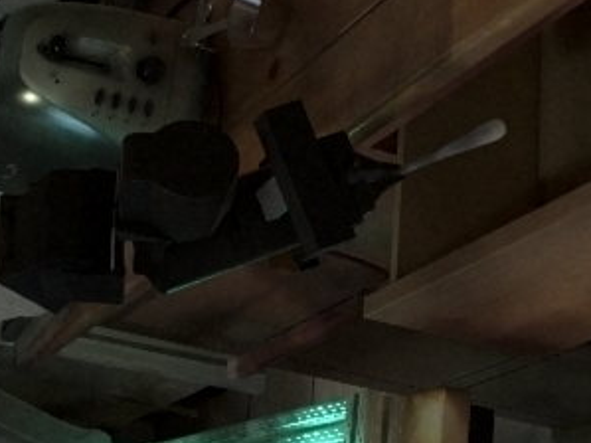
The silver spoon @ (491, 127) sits 1.0 meters from the camera.
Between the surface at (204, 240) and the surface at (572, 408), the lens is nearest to the surface at (204, 240).
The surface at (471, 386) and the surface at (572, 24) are 0.7 meters apart.
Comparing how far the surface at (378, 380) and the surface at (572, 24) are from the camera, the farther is the surface at (378, 380).
